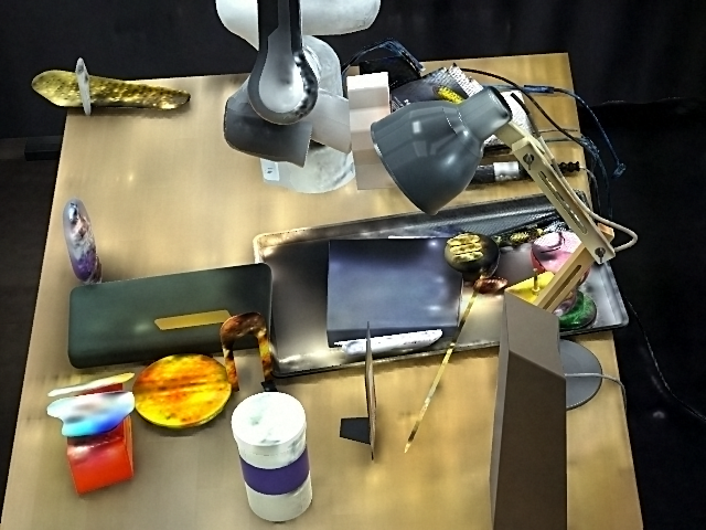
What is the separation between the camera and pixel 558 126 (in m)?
3.124

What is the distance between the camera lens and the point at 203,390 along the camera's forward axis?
8.889ft

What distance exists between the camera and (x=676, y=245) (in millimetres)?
3892

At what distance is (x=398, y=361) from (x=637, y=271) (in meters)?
1.232

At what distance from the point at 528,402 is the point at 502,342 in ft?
0.338

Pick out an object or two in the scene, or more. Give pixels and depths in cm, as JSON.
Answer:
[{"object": "dark green case", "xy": [209, 299], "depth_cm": 282.4}, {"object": "upright stand", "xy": [364, 433], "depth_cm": 264.7}, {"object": "desk lamp", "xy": [424, 163], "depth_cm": 237.6}, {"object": "red box", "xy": [89, 447], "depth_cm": 255.6}, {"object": "dark brown container", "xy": [542, 412], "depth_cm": 224.1}]

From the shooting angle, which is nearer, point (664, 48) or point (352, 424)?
point (352, 424)

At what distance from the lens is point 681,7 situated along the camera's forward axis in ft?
13.261

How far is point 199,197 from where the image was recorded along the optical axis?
308.3cm

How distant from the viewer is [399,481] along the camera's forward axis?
2576mm

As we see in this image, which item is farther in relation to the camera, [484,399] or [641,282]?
[641,282]

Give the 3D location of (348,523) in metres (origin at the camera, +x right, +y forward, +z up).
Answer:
(-0.007, 2.526, -0.353)

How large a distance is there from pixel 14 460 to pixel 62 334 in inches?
10.40

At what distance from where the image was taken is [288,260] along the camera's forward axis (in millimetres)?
2942

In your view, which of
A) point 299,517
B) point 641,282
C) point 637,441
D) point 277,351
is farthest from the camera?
point 641,282

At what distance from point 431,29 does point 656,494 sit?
1.218 metres

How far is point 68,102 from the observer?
10.750 feet

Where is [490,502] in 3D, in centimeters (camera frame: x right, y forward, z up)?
(18.8, 253.4, -32.6)
